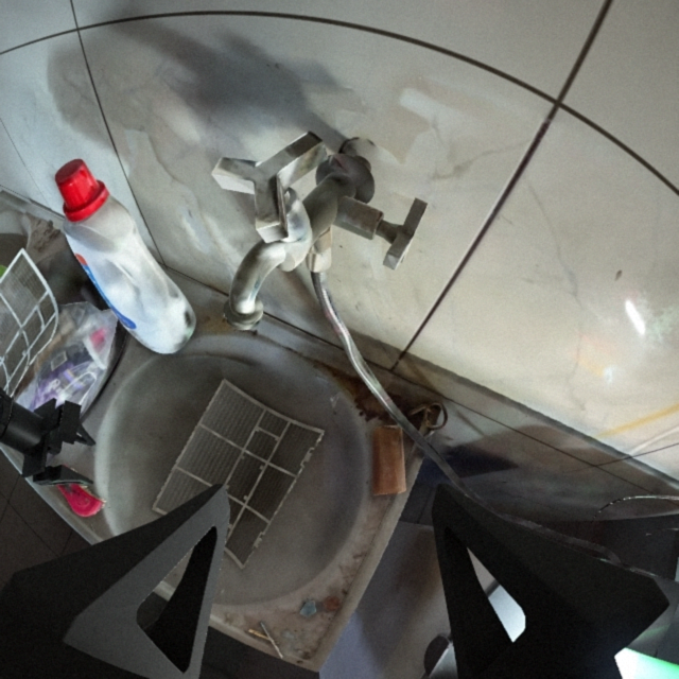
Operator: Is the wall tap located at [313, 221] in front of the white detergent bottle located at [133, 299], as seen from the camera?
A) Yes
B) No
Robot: A)
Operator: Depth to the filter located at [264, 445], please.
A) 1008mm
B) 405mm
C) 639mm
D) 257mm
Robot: C)
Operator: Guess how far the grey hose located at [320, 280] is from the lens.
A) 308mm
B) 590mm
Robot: A)
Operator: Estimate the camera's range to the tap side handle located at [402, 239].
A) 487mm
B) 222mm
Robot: B)
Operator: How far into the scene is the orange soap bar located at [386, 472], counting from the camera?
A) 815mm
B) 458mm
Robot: B)
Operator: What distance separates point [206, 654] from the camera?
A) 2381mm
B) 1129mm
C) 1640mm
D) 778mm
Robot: D)
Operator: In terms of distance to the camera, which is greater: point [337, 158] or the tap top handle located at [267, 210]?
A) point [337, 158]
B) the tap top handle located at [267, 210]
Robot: A)
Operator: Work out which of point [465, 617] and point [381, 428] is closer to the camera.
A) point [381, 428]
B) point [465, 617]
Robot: B)
